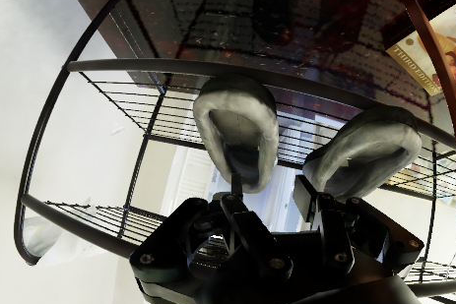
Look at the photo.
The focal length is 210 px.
> how far the point at 352,121 from gripper fingers
Measure in cm. No need to be exact.
approx 11cm
> Estimate the left/right move needed to align the gripper with the point at 330,105. Measure in cm. No need to be exact.
Close to 19cm to the right.
> How far vertically does the point at 330,105 sit from the gripper's forward line, in the gripper's own frame? Measure in cm. No need to be exact.
5cm up relative to the gripper axis.
